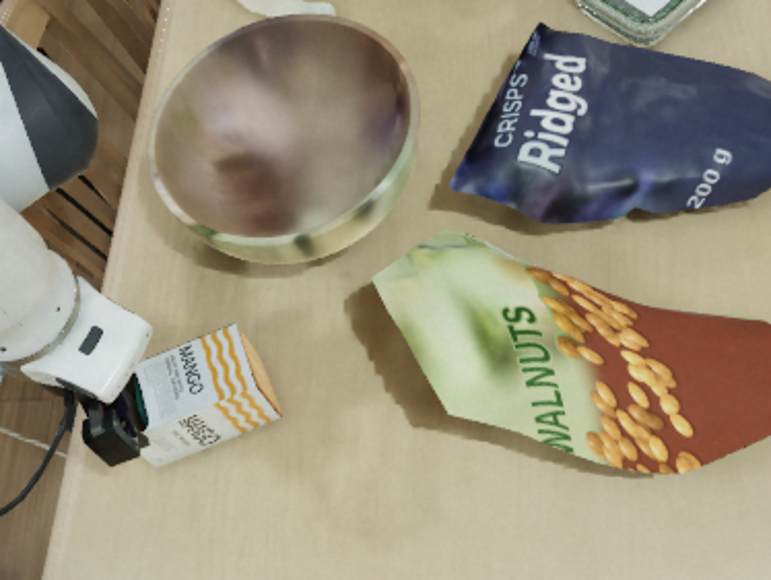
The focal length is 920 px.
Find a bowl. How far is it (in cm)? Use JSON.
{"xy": [256, 184], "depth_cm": 102.5}
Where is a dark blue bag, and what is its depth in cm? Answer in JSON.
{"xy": [561, 108], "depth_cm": 87.3}
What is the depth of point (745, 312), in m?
0.832
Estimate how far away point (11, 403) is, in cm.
186.0
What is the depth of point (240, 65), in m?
1.009
